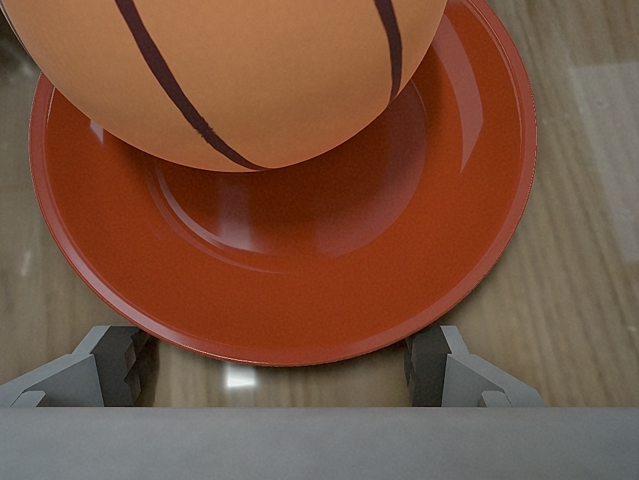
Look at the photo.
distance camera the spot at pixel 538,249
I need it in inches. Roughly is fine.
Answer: Somewhere near 7 in.
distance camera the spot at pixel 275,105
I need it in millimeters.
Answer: Close to 103 mm.
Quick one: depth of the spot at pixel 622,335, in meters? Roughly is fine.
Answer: It's roughly 0.16 m from the lens.
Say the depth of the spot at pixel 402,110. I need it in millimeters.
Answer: 182 mm or so.
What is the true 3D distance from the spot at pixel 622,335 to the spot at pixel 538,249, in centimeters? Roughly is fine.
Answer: That's roughly 4 cm.
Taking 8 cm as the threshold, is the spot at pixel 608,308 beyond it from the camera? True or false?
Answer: true
